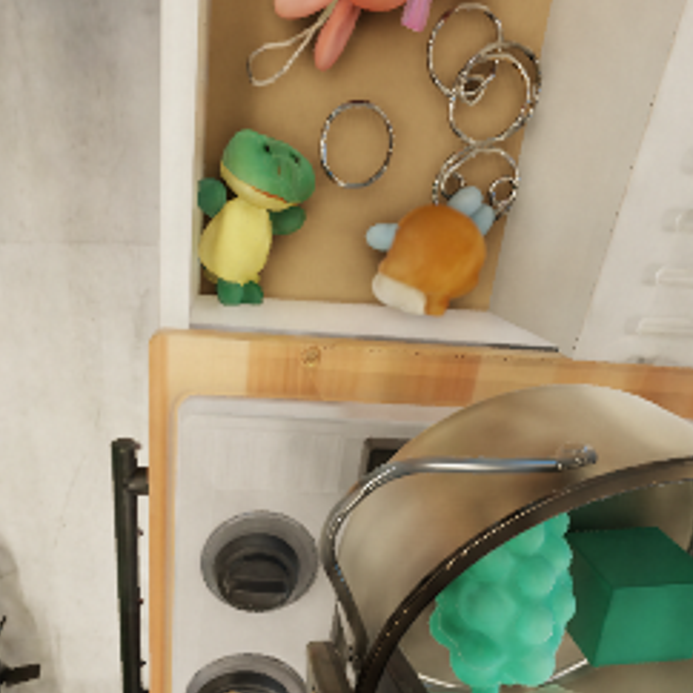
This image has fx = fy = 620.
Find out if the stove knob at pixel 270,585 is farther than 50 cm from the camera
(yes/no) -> no
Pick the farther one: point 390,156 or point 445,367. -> point 390,156
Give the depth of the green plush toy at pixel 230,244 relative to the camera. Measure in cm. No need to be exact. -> 28 cm
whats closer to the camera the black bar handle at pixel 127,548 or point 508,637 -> point 508,637
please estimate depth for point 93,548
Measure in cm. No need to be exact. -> 84 cm
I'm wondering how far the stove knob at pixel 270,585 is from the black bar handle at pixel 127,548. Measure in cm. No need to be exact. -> 12 cm
